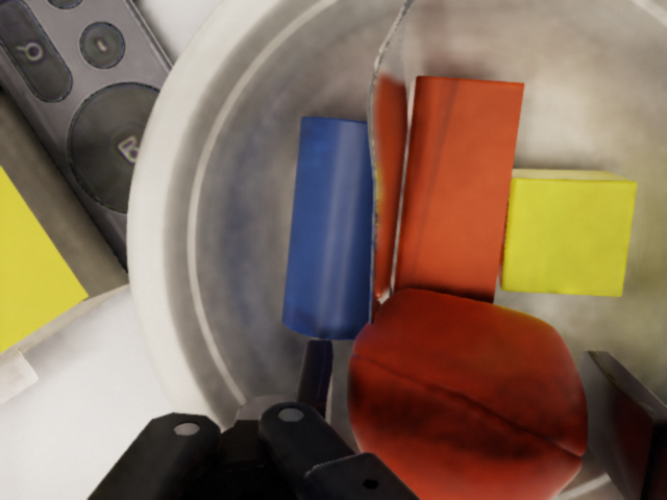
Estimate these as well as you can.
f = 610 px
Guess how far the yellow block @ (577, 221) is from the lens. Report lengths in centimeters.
15.5
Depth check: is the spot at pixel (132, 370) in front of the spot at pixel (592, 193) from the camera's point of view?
nope
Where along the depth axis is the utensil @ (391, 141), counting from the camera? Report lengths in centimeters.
13.5
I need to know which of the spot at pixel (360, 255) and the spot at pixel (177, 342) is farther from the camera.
spot at pixel (360, 255)
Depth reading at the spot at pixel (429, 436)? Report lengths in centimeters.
12.3
